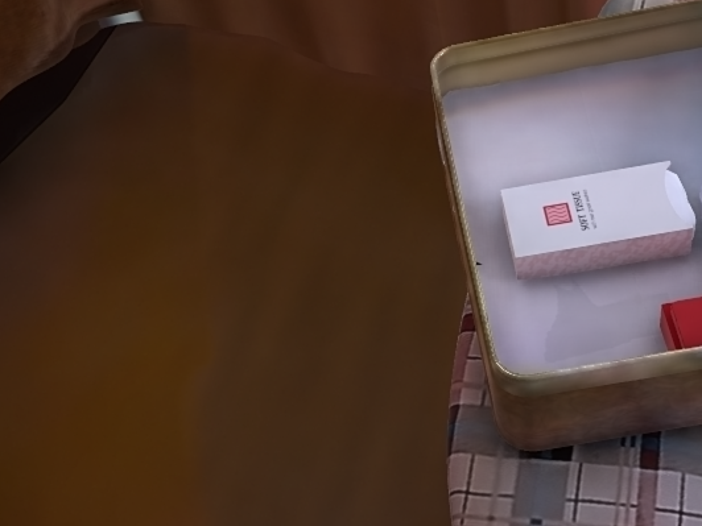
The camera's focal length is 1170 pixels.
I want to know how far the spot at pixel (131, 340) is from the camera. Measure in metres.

Approx. 1.29 metres.

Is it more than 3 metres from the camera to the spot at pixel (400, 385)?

No.

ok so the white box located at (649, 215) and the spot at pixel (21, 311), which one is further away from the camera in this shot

The spot at pixel (21, 311).

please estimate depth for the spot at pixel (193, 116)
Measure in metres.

Approx. 1.49 metres.

